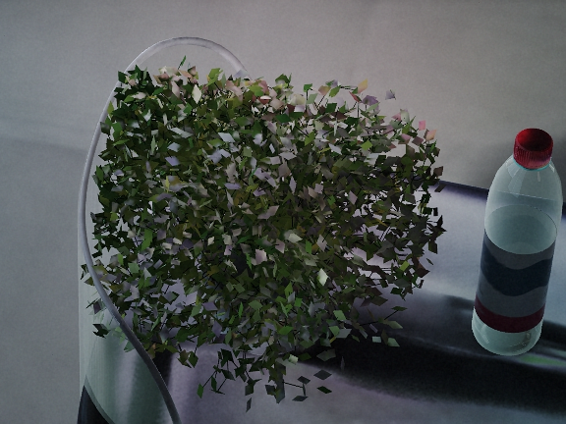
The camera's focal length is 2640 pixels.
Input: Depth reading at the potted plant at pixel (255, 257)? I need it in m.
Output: approximately 2.1 metres
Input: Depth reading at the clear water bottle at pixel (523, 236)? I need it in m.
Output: approximately 2.2 metres
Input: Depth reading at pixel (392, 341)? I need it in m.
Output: approximately 2.2 metres
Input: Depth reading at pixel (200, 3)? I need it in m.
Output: approximately 3.7 metres
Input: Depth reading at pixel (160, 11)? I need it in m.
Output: approximately 3.7 metres
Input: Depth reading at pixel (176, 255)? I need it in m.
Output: approximately 2.2 metres
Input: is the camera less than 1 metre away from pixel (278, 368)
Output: no
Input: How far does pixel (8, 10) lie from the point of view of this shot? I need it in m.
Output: approximately 3.7 metres
